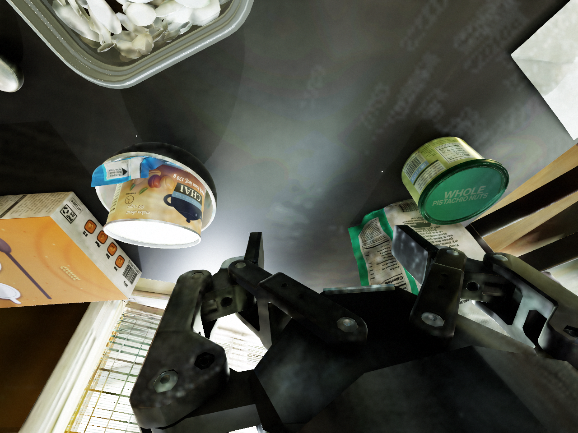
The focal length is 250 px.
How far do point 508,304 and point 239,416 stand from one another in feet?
0.413

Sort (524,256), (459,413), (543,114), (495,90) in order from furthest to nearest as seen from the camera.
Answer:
1. (524,256)
2. (543,114)
3. (495,90)
4. (459,413)

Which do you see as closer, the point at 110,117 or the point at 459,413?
the point at 459,413

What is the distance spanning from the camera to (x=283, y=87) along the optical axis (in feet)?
0.800

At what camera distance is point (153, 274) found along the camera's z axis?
459 mm

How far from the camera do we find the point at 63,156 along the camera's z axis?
0.284 metres

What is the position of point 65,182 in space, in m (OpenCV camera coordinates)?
(-0.282, -0.042, 0.309)

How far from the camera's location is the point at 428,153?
28.4cm

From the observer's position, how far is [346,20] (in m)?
0.209

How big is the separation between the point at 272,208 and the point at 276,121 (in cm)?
12.9

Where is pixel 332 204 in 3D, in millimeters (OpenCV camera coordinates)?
(64, -17, 357)

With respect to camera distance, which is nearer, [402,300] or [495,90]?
[402,300]

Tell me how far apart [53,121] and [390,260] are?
0.402 metres

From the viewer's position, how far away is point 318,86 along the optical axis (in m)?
0.245

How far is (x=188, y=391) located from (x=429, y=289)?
0.080m

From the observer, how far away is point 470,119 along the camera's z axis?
10.91 inches

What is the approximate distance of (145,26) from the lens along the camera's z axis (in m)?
0.168

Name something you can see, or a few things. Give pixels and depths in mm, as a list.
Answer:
- plastic container (81, 61): 168 mm
- green round lid (442, 201): 275 mm
- small can (174, 185): 232 mm
